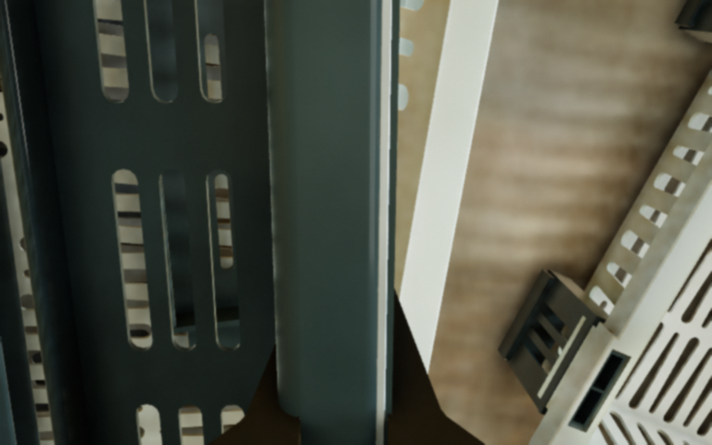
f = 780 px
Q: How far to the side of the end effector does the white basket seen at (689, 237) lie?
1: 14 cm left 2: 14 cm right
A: 2
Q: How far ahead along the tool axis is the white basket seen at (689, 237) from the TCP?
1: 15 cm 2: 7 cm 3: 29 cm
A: 1
